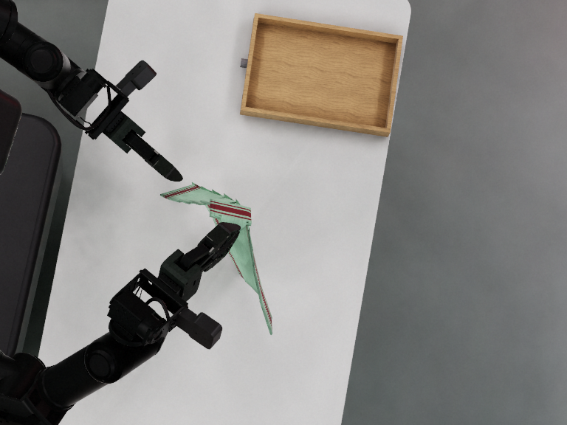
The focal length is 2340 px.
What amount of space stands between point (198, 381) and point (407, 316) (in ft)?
3.22

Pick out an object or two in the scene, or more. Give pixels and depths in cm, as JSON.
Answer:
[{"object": "wooden container", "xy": [322, 91], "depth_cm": 464.9}, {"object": "hand towel", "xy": [226, 208], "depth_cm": 407.1}]

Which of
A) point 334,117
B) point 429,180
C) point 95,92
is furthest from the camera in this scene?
point 429,180

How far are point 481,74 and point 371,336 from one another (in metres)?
0.68

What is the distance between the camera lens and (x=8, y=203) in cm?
502.9

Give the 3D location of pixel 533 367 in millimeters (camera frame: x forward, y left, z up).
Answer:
(5395, -576, -358)

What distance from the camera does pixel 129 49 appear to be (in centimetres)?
463.9

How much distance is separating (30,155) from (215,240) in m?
1.19

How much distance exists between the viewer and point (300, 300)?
4.57m

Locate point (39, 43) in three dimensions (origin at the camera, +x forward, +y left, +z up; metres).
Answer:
(4.342, 0.453, 0.313)

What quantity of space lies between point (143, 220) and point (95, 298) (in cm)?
18.0

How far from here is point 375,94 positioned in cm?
465.6

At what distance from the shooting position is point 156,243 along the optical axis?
4569 millimetres

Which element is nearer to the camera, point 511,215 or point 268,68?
point 268,68

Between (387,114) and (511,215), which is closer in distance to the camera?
(387,114)

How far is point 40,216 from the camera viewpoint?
5031 millimetres

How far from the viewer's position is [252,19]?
15.323 ft

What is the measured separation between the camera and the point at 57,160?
5064mm
